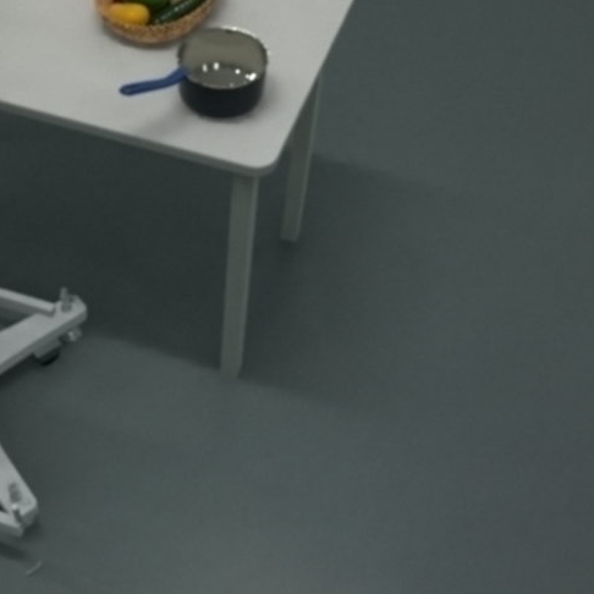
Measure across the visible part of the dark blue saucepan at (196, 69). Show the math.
Physical size: about 15.9 cm
Endpoints: (187, 107), (208, 28)
Size in the image = sqrt((208 - 187)^2 + (107 - 28)^2) = 82 px
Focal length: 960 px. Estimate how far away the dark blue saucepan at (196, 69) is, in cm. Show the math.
Depth = focal length * physical size / size in the image = 960 * 15.9 / 82 = 186.1 cm
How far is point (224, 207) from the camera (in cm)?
266.5
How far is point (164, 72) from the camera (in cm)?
186.2
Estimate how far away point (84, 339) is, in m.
2.40
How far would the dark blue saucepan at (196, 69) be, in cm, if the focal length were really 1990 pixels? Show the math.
Depth = focal length * physical size / size in the image = 1990 * 15.9 / 82 = 385.9 cm
